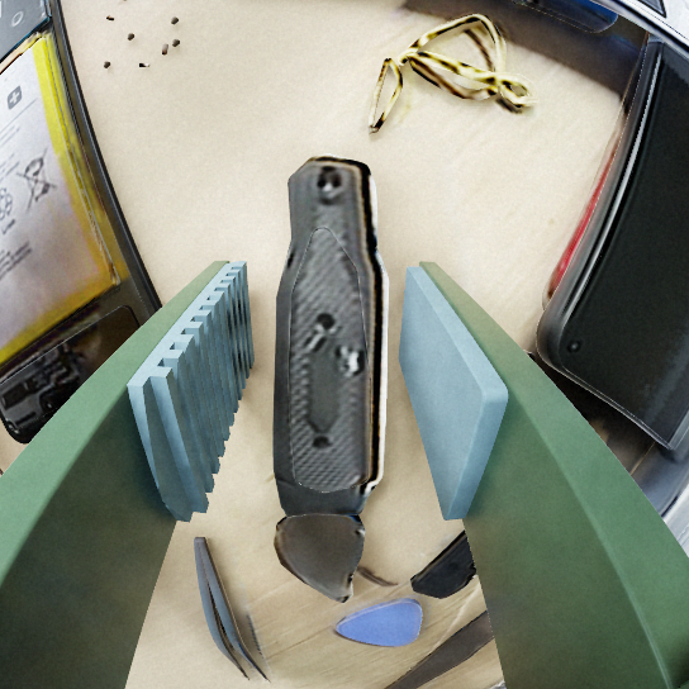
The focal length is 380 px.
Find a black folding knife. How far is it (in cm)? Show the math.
Location: (313, 408)
Endpoints: (273, 376), (386, 379)
Size in pixels = √((386 − 273)² + (379 − 376)²) = 113 px
Actual size ≈ 2.4 cm
Distance from the camera = focal length × actual size / size in pixels = 380 × 2.4 / 113 = 8.1 cm
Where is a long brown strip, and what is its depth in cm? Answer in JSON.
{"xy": [440, 660], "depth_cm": 10.6}
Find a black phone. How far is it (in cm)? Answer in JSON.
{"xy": [670, 309], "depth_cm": 7.0}
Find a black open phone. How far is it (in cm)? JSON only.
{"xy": [3, 186], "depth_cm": 7.3}
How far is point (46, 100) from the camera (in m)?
0.070
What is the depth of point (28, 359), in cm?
8.2
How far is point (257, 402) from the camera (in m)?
0.090
